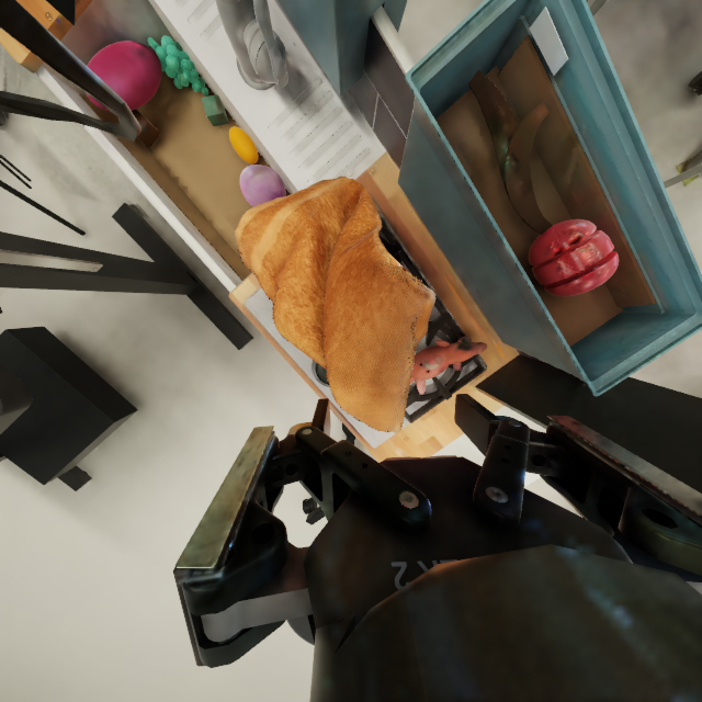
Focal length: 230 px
Input: How far does the camera sit from the faucet at (248,25)? Report lengths in mm. Just the number.
Output: 212
Input: How far does the camera sit from the orange towel at (339,304)? Report lengths in mm. Just the number.
Output: 172
Input: How far does the camera sit from the spot at pixel (128,102)? Report lengths in mm. Just the number.
Output: 297
